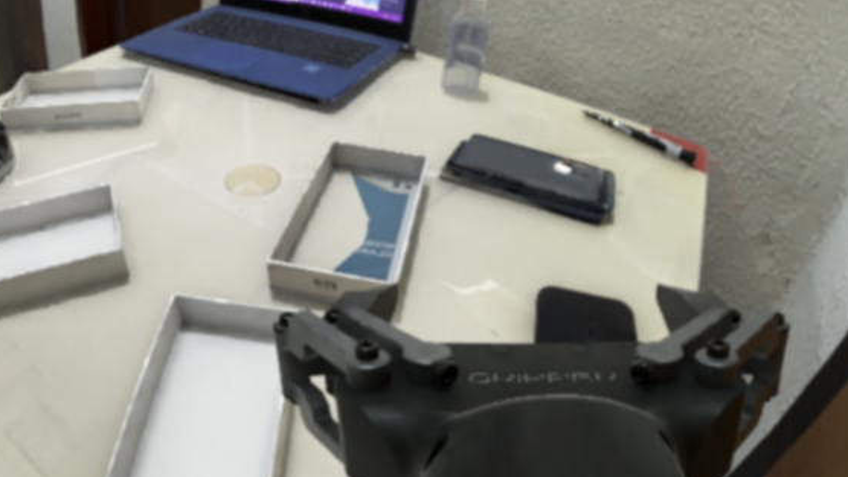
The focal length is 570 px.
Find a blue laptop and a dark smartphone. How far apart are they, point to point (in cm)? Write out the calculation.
Blue laptop: pixel (284, 34), depth ≈ 72.4 cm
Dark smartphone: pixel (572, 177), depth ≈ 54.4 cm
Offset in the image plane ≈ 41.7 cm
Depth offset = 72.4 - 54.4 = 18.0 cm
Total distance = √(offset in the image plane² + depth offset²) = √(41.7² + 18.0²) = 45.4 cm
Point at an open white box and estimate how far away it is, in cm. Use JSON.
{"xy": [54, 253], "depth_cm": 33.2}
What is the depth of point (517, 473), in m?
0.07
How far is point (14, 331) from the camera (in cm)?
27.0
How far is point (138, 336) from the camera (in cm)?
30.4
